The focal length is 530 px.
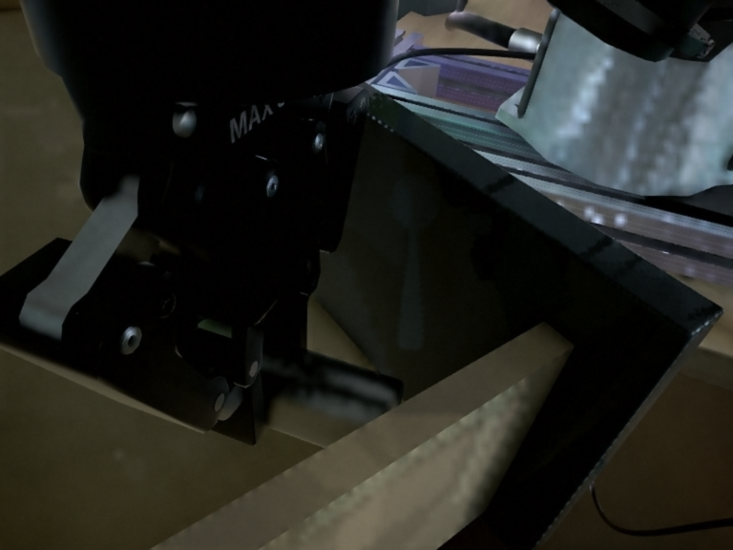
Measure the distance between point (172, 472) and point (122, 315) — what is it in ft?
0.52

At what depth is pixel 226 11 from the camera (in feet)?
0.26

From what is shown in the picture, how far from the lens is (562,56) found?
36.0 cm

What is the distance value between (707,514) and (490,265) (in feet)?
3.81

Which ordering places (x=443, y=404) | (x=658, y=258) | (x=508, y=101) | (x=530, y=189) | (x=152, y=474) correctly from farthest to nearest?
1. (x=508, y=101)
2. (x=658, y=258)
3. (x=152, y=474)
4. (x=530, y=189)
5. (x=443, y=404)

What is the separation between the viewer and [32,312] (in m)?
0.09

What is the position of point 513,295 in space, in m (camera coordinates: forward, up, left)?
(0.175, -0.007, -0.049)

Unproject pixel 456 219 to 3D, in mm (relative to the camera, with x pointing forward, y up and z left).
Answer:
(186, 20, -32)

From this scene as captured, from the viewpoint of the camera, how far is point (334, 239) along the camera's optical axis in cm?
19.3

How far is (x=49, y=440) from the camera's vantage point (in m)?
0.23

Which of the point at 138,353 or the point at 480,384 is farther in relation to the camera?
the point at 480,384

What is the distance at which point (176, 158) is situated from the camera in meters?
0.10

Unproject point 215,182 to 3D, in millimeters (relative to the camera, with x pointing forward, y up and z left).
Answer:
(110, 19, 32)

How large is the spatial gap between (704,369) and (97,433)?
341mm

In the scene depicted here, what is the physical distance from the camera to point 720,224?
347 mm

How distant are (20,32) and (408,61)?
42.8cm

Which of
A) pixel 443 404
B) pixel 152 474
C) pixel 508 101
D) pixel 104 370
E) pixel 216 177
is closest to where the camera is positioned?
pixel 104 370

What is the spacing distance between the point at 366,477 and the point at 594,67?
0.32 metres

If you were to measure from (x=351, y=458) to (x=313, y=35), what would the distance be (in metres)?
0.09

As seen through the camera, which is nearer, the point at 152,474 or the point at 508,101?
the point at 152,474

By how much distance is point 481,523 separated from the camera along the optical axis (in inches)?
22.40

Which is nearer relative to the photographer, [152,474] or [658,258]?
[152,474]

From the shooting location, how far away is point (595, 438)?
16.6 cm
